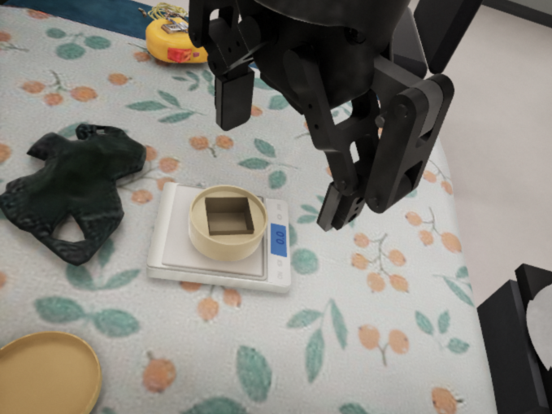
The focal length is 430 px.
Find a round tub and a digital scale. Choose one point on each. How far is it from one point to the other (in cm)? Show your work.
Round tub: at (228, 211), depth ≈ 40.4 cm
Digital scale: at (249, 272), depth ≈ 37.7 cm
Difference across the image ≈ 5.8 cm
Depth difference = 40.4 - 37.7 = 2.7 cm
Total distance = sqrt(difference across the image^2 + depth difference^2) = sqrt(5.8^2 + 2.7^2) = 6.4 cm
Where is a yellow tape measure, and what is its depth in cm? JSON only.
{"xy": [162, 33], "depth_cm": 54.6}
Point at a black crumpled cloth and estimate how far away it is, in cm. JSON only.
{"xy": [75, 165], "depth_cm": 40.2}
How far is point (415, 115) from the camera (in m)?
0.151
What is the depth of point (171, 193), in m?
0.409
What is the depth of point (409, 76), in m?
0.162
